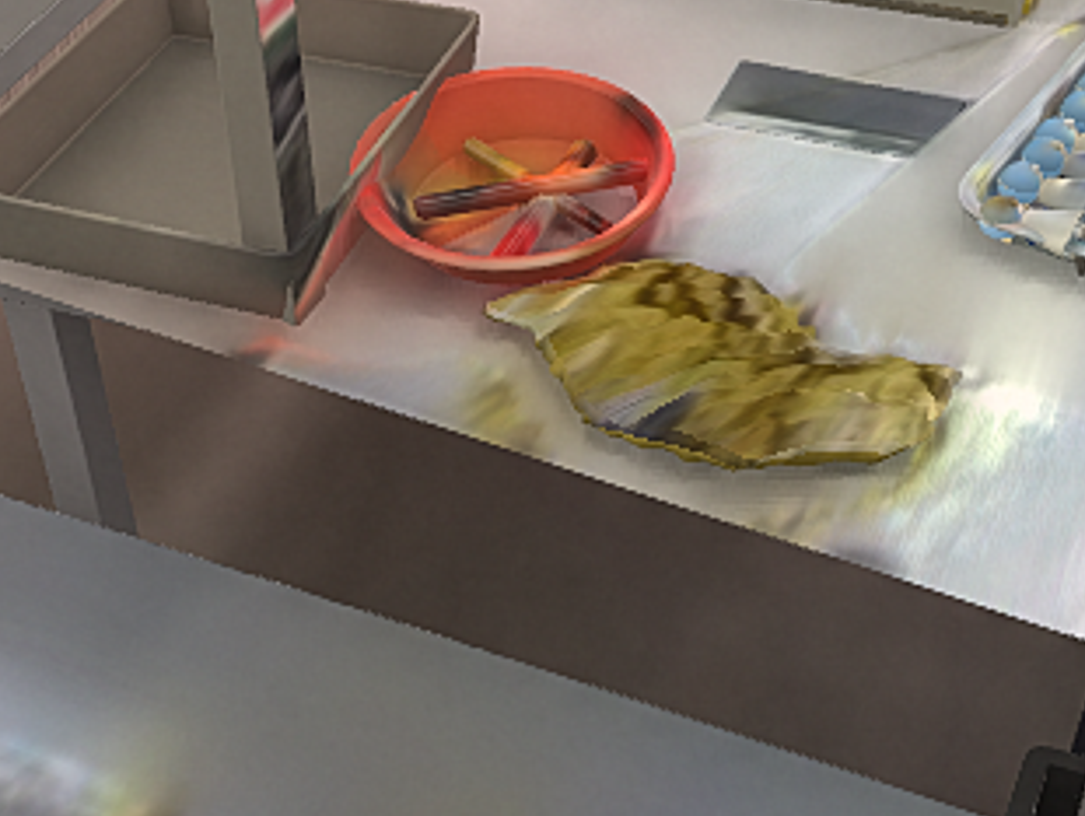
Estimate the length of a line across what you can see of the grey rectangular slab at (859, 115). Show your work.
Actual size ≈ 13.3 cm
Edge pixels: (721, 90), (937, 129)
Size in pixels = sqrt((937 - 721)^2 + (129 - 90)^2) = 219 px
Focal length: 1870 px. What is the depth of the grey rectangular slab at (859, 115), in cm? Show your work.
Distance from the camera = focal length * actual size / size in pixels = 1870 * 13.3 / 219 = 113.6 cm
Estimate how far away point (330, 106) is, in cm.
117.4
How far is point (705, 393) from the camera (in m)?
0.912
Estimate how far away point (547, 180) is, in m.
1.062
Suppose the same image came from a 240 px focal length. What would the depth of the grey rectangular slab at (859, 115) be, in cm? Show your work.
Distance from the camera = focal length * actual size / size in pixels = 240 * 13.3 / 219 = 14.6 cm
